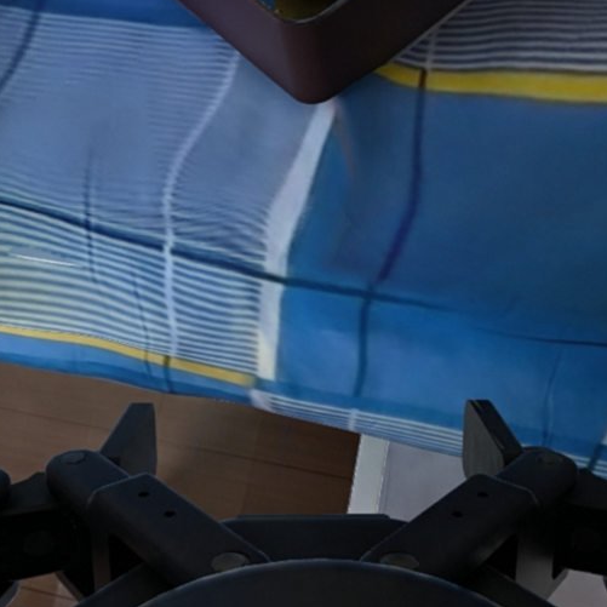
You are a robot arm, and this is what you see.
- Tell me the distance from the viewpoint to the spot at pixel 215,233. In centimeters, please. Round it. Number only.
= 28
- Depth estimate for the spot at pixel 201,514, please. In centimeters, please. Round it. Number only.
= 12
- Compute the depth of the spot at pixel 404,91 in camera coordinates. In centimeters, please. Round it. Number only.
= 29
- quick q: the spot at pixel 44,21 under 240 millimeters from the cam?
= no
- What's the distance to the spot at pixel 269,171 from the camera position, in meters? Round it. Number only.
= 0.29
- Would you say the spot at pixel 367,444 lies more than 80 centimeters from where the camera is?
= no
